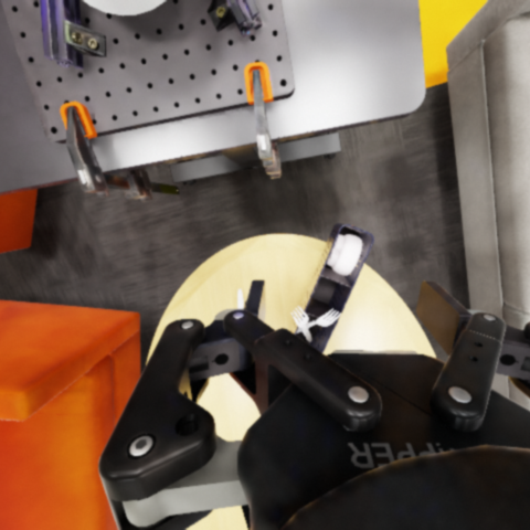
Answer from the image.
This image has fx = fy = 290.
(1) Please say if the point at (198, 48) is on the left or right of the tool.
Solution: left
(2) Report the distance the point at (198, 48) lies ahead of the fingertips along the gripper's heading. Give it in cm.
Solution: 23.4 centimetres
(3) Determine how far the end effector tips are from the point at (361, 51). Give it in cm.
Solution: 30.9 centimetres
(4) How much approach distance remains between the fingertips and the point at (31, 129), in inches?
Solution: 9.4 inches
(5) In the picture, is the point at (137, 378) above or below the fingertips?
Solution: below
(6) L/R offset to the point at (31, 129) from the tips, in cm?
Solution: left 34.9 centimetres
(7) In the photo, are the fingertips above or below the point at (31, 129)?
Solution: below
